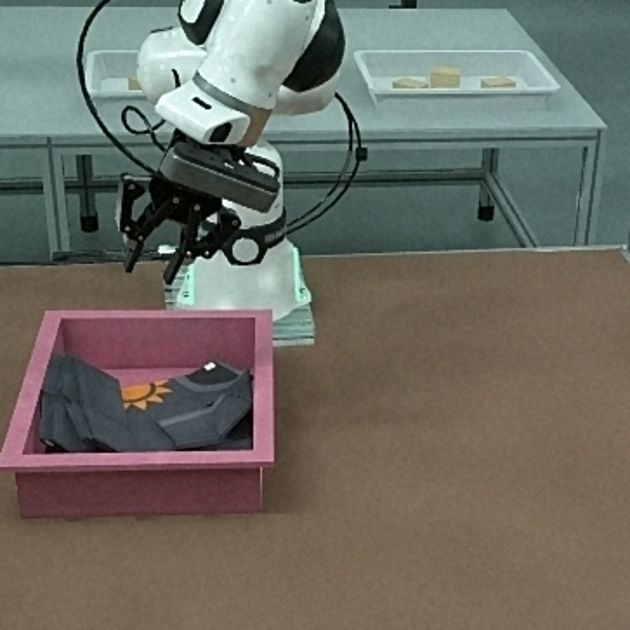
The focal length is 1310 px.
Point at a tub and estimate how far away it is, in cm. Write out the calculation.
Position in the image: (52, 495)
Edge pixels: (12, 415), (274, 412)
Size in the image = √((274 - 12)² + (415 - 412)²) = 262 px
Physical size ≈ 28.8 cm
Depth = focal length · physical size / size in the image = 1310 · 28.8 / 262 = 144.0 cm
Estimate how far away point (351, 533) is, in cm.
143.5
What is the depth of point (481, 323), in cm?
187.7
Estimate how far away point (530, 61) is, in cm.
315.8
